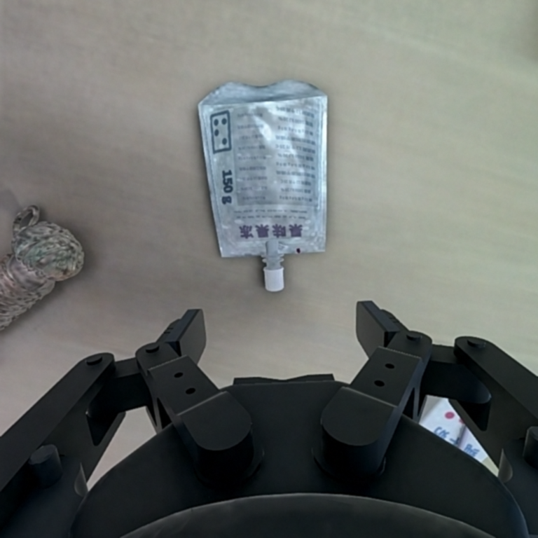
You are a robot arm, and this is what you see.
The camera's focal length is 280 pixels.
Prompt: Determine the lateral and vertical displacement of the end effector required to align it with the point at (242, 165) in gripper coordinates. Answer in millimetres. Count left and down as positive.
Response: [+23, -84]

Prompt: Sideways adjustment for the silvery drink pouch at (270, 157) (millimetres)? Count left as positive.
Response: +5

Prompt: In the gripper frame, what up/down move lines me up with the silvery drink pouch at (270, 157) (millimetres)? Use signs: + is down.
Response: -89

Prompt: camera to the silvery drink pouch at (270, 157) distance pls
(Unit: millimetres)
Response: 177

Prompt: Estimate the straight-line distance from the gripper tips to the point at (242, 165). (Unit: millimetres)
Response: 99

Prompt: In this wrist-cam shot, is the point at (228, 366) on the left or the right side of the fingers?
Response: left

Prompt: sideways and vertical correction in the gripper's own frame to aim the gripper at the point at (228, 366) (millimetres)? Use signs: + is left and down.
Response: [+42, +77]

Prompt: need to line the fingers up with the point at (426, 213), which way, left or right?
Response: right

